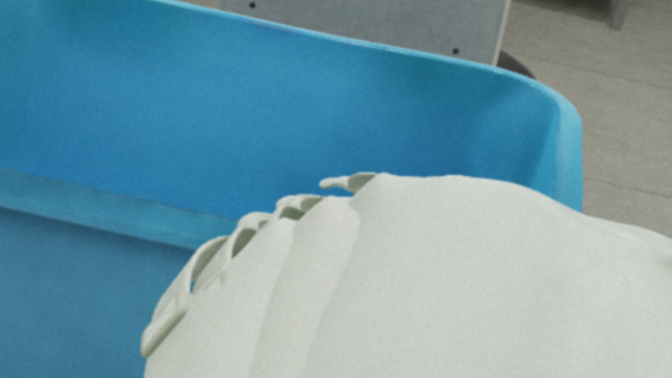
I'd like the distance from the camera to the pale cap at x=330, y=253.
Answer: Roughly 0.341 metres.
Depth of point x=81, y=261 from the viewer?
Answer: Roughly 0.516 metres.
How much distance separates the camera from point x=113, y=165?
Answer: Roughly 0.720 metres.
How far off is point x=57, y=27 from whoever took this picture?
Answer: Roughly 0.693 metres.
